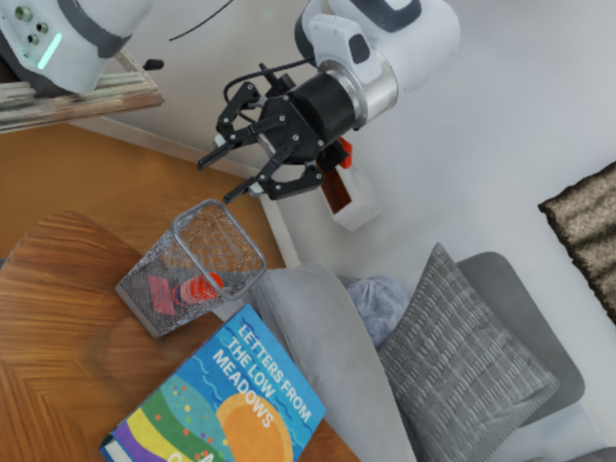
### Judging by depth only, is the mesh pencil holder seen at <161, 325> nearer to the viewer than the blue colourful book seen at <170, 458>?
no

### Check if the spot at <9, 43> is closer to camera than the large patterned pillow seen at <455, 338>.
yes

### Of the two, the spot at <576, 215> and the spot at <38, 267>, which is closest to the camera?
the spot at <38, 267>

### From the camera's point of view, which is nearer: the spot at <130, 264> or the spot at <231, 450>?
the spot at <231, 450>

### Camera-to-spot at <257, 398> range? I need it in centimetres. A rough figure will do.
58 cm

